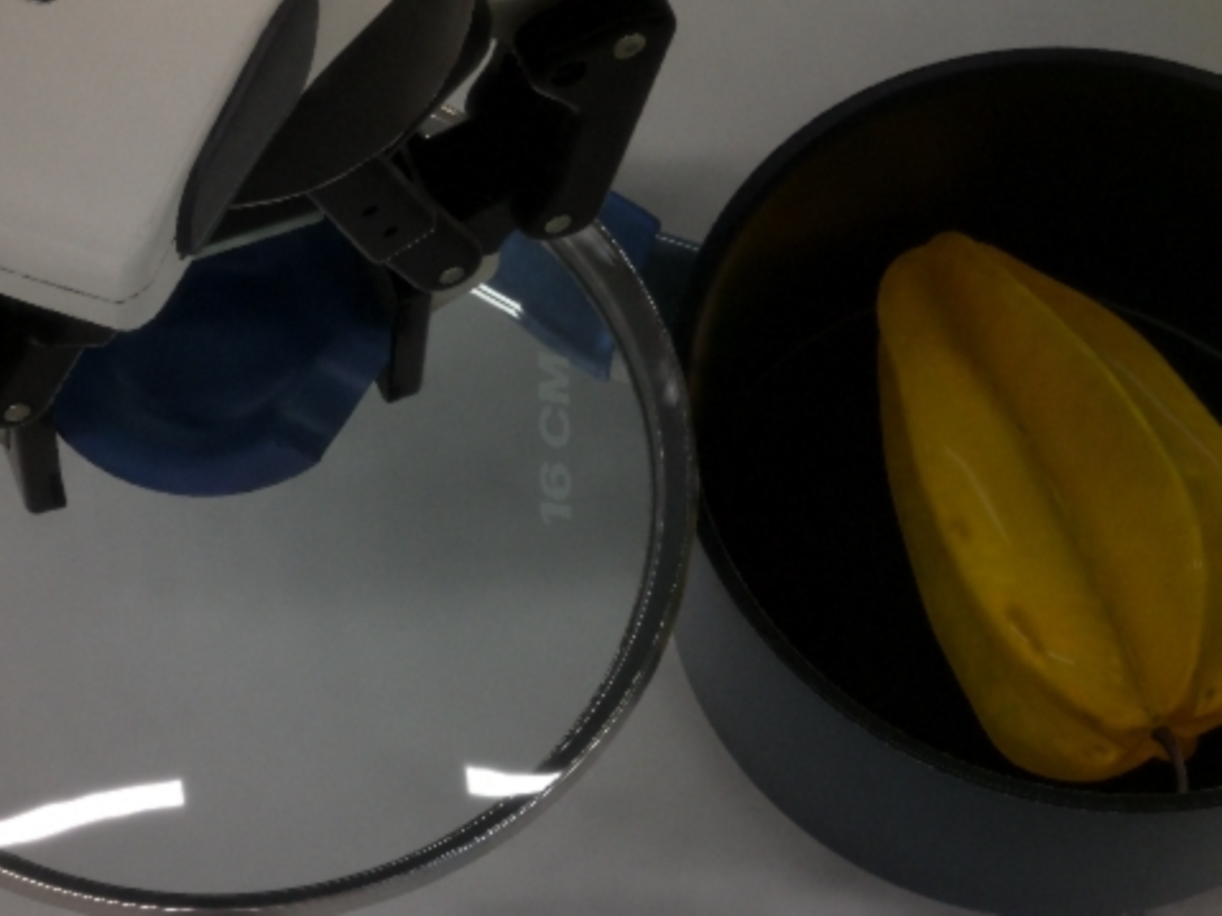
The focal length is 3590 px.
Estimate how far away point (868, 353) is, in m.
0.82
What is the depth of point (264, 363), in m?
0.60
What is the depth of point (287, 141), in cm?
47.4
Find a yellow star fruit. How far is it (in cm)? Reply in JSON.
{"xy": [1085, 600], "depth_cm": 72.7}
